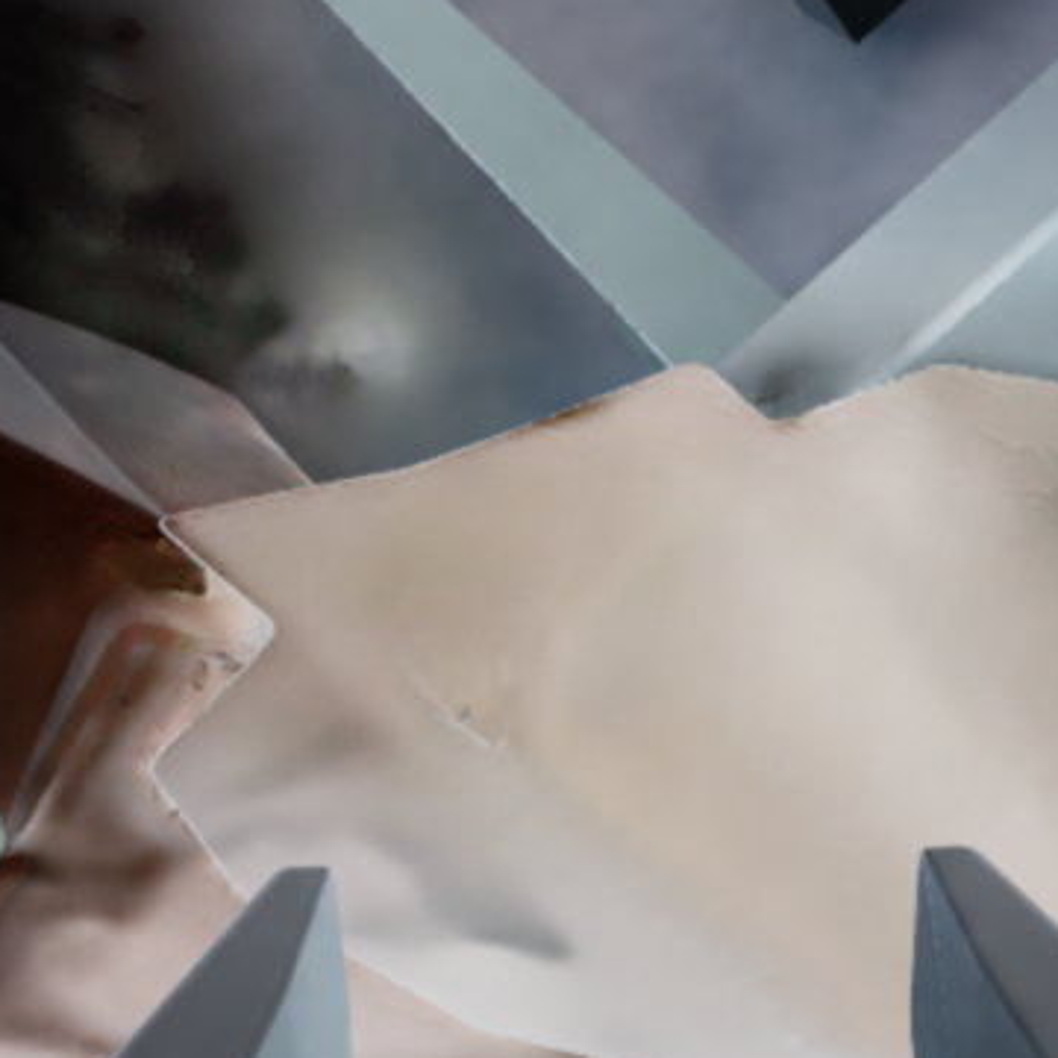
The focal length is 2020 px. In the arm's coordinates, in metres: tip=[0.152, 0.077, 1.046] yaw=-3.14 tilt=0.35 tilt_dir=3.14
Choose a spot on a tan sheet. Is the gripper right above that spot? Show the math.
Tan sheet: at (545, 765)
Spot straight below the gripper: above the picture
Gap right in the picture: about 0.072 m
Gap up in the picture: about -0.181 m
Picture right, in the arm's axes = (cos(yaw), sin(yaw)) = (cos(-3.14), sin(-3.14)) = (-1.000, -0.002)
Picture up, in the arm's axes = (-sin(yaw), cos(yaw)) = (0.002, -1.000)
Move = gap right * picture right + gap up * picture up = 0.072 * (-1.000, -0.002) + (-0.181) * (0.002, -1.000) = (-0.072, 0.181) m
Target = tip + move = (0.152, 0.077) + (-0.072, 0.181) = (0.080, 0.258) m
Distance to move = sqrt((-0.072)^2 + 0.181^2) = 0.195 m
Lined up (within 0.02 m)? 0.195 >= 0.02, so no
